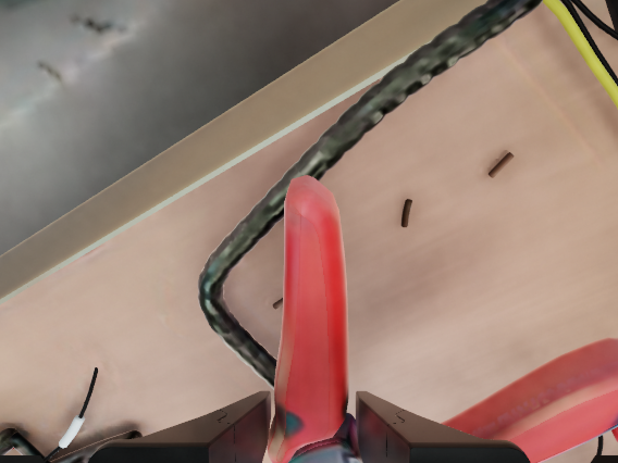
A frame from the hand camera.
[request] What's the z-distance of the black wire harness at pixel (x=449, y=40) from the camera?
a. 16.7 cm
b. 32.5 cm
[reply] a
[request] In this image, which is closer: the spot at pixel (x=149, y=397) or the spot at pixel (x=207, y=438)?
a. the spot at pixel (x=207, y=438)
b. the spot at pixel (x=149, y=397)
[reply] a
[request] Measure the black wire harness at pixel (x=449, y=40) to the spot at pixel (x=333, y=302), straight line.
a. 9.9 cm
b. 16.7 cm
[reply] a
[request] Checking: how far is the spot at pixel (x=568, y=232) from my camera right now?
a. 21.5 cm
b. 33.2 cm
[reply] a
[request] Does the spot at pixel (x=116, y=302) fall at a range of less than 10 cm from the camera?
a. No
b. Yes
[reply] a
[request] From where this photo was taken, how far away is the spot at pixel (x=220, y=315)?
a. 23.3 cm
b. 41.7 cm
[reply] a
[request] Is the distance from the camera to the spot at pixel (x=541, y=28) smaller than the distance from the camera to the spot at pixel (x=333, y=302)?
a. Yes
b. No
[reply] b
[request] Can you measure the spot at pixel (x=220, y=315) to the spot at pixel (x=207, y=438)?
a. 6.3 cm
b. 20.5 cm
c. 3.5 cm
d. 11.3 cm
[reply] d
